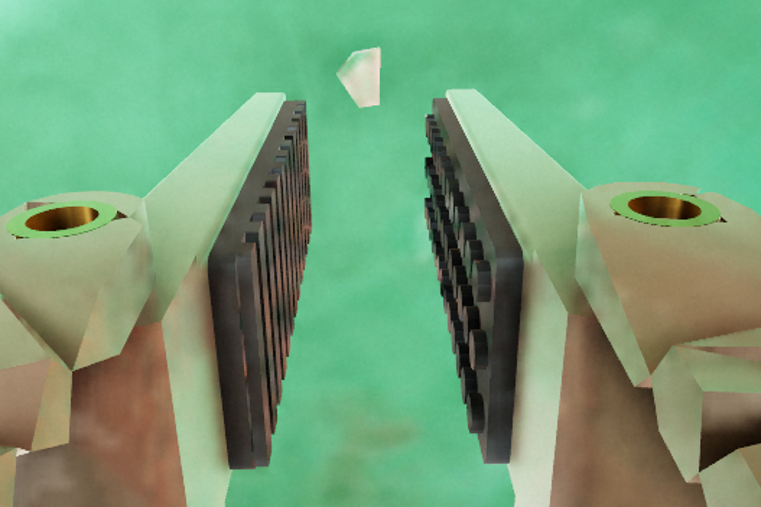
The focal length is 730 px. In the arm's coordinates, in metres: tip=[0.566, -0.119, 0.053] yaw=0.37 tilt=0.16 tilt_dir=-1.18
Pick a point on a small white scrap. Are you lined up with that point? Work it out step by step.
Small white scrap: at (361, 64)
Where the gripper would land: (365, 81)
Gap right in the picture ≈ -0.001 m
Gap up in the picture ≈ 0.003 m
Picture right, in the arm's axes = (cos(yaw), sin(yaw)) = (cos(0.37), sin(0.37)) = (0.932, 0.362)
Picture up, in the arm's axes = (-sin(yaw), cos(yaw)) = (-0.362, 0.932)
Move = gap right × picture right + gap up × picture up = -0.001 × (0.932, 0.362) + 0.003 × (-0.362, 0.932) = (-0.002, 0.002) m
New position = tip + move = (0.566, -0.119) + (-0.002, 0.002) = (0.564, -0.117) m
Distance to move = √((-0.002)² + 0.002²) = 0.003 m
Lined up (within 0.02 m)? 0.003 < 0.02, so yes
